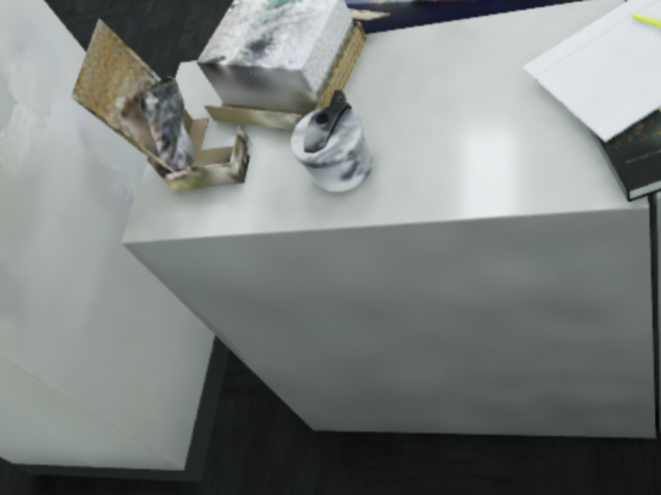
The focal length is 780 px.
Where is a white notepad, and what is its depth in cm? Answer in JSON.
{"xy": [618, 88], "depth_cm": 124.4}
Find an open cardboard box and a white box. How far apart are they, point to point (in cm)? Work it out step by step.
Open cardboard box: pixel (113, 89), depth ≈ 137.3 cm
White box: pixel (277, 30), depth ≈ 146.5 cm
Gap in the image plane ≈ 30.7 cm
Depth gap = 146.5 - 137.3 = 9.2 cm
Total distance = √(gap in the image plane² + depth gap²) = √(30.7² + 9.2²) = 32.0 cm
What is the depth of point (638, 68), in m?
1.25
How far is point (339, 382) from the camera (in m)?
1.90
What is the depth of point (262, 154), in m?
1.47
